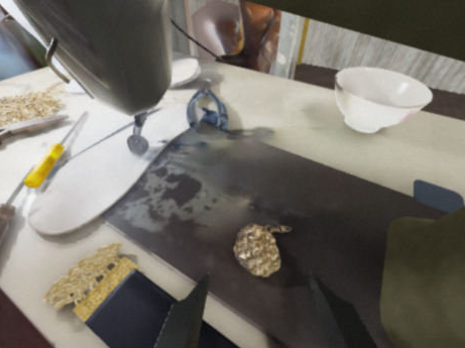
In the wrist cam view, is the white container at (396, 97) up or down from where the gripper points, and by how much?
A: up: 5.7 inches
B: down: 5.7 inches
A: up: 5.7 inches
Tell me the horizontal and vertical moves to align the end effector with the white insole at (89, 188).
A: right: 6.7 inches / down: 1.5 inches
B: right: 6.7 inches / up: 1.5 inches
C: left: 6.7 inches / up: 1.5 inches
D: left: 6.7 inches / down: 1.5 inches
C: left: 6.7 inches / up: 1.5 inches
displacement to the spot at pixel (4, 232), fingertip origin, gripper axes
A: right: 8.5 inches / up: 0.4 inches / forward: 1.5 inches
B: left: 8.5 inches / up: 0.4 inches / forward: 1.5 inches
B: left: 8.5 inches / up: 0.4 inches / forward: 1.5 inches
Please state the horizontal and vertical adjustment that aligns the gripper's axis with the spot at pixel (164, 179).
A: right: 3.8 inches / down: 1.8 inches
B: left: 3.8 inches / down: 1.8 inches
C: left: 3.8 inches / up: 1.8 inches
D: right: 3.8 inches / up: 1.8 inches
C: left: 3.8 inches / up: 1.8 inches
how much left or right till im lined up with the white container at (396, 97)
A: right: 8.2 inches
B: left: 8.2 inches
A: right: 8.2 inches
